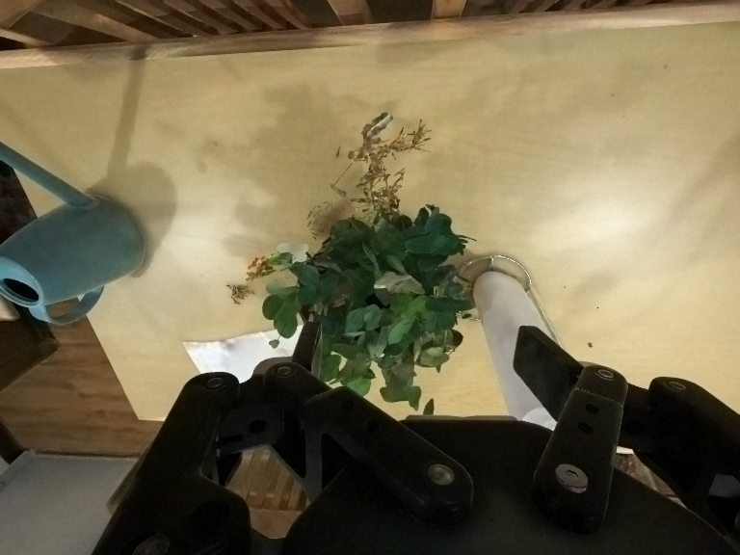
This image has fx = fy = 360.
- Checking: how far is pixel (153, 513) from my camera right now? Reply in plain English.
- Pixel (153, 513) has a depth from the camera of 6.2 centimetres.
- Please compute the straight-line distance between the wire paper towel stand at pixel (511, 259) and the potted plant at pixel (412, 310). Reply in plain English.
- Measured point to point, the wire paper towel stand at pixel (511, 259) and the potted plant at pixel (412, 310) are 26.2 centimetres apart.
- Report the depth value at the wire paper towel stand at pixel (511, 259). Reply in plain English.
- The wire paper towel stand at pixel (511, 259) lies at roughly 56.0 centimetres from the camera.
